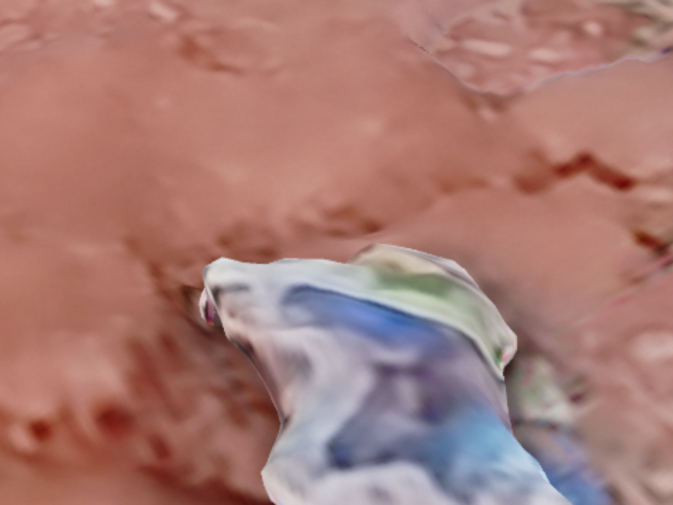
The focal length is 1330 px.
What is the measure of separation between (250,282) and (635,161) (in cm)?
12.1

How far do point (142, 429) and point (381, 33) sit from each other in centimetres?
15.6

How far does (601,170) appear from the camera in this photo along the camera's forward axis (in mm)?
359

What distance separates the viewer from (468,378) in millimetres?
279

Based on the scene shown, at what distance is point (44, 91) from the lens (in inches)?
15.16

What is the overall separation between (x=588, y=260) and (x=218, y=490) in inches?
4.47

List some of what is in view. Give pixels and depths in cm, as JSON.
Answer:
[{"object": "crumpled wrapper", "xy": [363, 416], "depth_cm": 26.5}]

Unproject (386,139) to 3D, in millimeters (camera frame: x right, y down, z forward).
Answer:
(14, -31, 365)

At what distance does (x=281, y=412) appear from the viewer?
0.910 feet

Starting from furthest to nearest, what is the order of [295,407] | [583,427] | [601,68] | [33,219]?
[601,68]
[33,219]
[583,427]
[295,407]

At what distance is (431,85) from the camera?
37.5 centimetres

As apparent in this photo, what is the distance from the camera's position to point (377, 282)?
302 mm

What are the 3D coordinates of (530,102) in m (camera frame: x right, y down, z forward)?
(0.055, -0.043, 0.377)

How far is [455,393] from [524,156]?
0.109 metres

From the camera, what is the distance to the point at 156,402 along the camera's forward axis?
29.5 cm

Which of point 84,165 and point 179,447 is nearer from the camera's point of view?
point 179,447

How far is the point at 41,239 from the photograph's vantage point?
0.339 m
